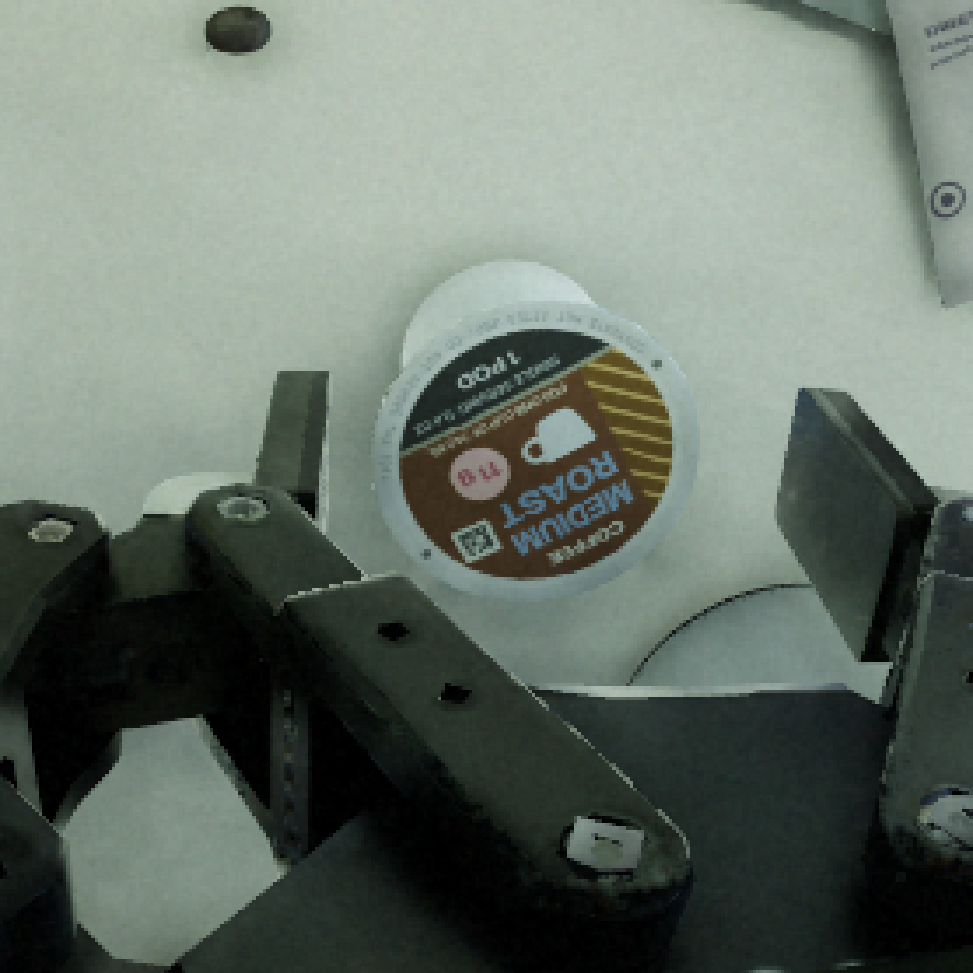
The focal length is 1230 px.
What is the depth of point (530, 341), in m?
0.177
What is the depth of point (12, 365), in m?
0.224
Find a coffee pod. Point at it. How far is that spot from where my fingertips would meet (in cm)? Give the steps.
Where the fingertips would meet: at (554, 429), depth ~ 17.3 cm
Coffee pod: at (512, 442), depth ~ 18.2 cm
Ahead = object depth - fingertip depth = 18.2 - 17.3 = 0.9 cm
Right of the fingertips ~ -0.5 cm
Down from the fingertips ~ 0.3 cm
Distance = sqrt(ahead**2 + right**2 + down**2) = sqrt(0.9**2 + (-0.5)**2 + 0.3**2) = 1.1 cm
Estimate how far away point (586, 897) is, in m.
0.067
